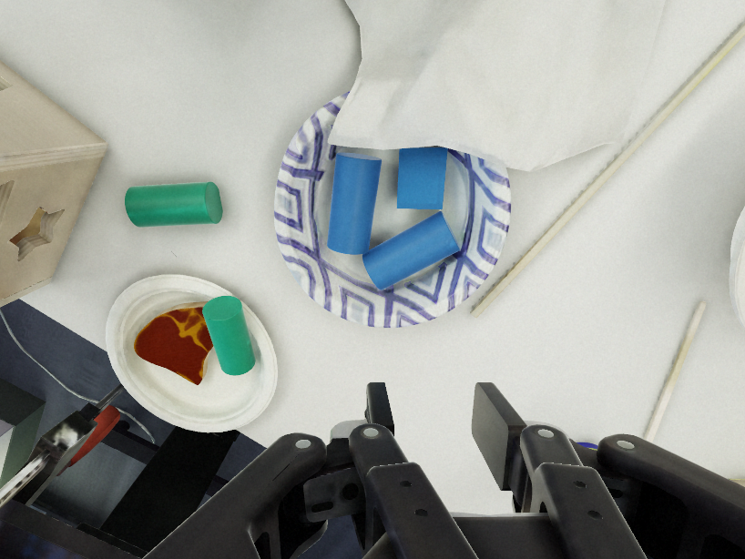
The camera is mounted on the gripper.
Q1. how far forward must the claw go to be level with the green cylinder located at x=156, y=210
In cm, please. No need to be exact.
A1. 17 centimetres from the fingertips.

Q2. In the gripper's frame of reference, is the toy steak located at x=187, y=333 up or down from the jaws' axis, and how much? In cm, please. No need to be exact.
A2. Move 3 centimetres down.

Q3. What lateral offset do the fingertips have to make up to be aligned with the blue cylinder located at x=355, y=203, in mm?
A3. Estimate: 26 millimetres left.

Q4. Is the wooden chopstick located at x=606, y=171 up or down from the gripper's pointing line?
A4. It's up.

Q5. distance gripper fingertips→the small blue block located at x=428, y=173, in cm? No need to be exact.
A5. Roughly 17 centimetres.

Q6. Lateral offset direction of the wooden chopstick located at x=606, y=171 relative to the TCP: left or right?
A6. From what I can see, right.

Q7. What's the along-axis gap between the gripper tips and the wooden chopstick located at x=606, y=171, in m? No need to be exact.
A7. Something like 0.15 metres.

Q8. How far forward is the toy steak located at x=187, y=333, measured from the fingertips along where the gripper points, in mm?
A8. About 197 millimetres along the axis.

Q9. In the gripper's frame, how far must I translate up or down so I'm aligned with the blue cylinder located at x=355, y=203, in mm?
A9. Move 70 millimetres up.

